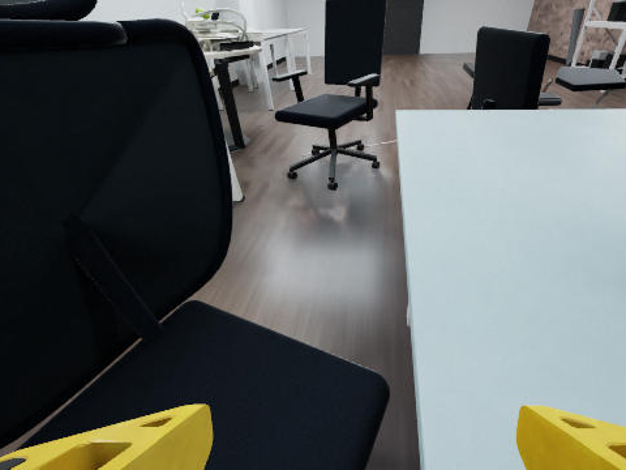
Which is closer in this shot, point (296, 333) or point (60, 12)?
point (60, 12)

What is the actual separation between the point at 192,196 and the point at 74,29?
0.285m

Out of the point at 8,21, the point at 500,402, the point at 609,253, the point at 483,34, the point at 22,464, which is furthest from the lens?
the point at 483,34

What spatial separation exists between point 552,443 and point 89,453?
0.102 m

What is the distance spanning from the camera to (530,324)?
23.9 centimetres

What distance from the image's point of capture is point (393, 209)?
1.759 meters

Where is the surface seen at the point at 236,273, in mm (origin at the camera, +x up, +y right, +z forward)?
(-176, -335, 1461)

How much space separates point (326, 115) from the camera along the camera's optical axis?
177.9 centimetres

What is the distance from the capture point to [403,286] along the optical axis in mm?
1262

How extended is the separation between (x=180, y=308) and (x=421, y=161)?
0.569 meters

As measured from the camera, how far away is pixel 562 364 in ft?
0.683

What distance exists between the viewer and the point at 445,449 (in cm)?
18.0

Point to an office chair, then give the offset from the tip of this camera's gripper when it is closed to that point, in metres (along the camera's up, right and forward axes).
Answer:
(317, 115), offset (0.753, 0.029, 1.710)

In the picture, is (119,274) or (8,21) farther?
(119,274)

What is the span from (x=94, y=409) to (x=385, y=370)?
0.757m

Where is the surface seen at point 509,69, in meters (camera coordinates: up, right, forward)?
(0.507, 0.606, 0.859)

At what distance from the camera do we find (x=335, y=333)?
1.122 meters

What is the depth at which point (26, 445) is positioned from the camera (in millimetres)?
497
